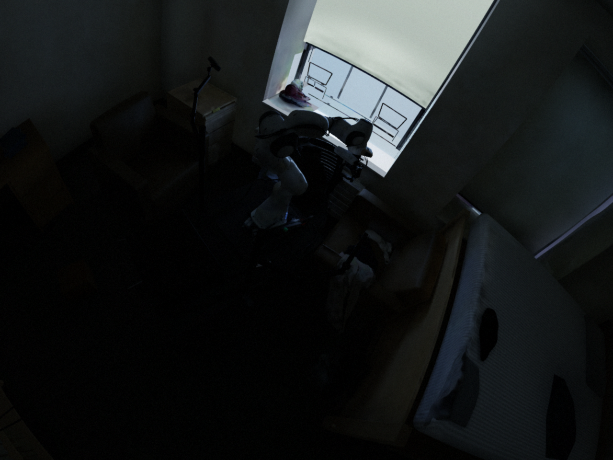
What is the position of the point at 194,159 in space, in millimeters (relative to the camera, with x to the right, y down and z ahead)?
(-934, -586, 2193)

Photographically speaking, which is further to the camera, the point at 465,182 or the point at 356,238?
the point at 356,238

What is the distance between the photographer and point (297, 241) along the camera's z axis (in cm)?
168.0

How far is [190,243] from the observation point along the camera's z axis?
1378mm

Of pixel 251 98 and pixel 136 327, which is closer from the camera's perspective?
pixel 136 327

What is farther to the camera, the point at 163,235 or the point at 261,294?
the point at 261,294

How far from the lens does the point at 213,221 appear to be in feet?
5.223

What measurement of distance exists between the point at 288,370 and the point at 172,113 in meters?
2.274

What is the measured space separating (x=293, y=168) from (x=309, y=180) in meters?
0.823

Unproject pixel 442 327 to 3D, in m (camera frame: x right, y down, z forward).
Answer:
(0.894, 0.639, 1.638)

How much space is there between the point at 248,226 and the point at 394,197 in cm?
129.8

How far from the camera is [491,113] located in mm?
1416

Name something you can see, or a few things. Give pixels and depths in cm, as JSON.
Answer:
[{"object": "white cloth", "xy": [385, 245], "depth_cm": 222.3}, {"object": "shirt", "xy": [345, 295], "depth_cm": 174.4}]

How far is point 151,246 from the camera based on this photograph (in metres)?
1.303

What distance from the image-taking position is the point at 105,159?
166.5 centimetres

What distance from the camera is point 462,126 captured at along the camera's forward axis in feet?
5.221

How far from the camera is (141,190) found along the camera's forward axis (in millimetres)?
1676

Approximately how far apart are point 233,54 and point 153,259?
6.257 feet
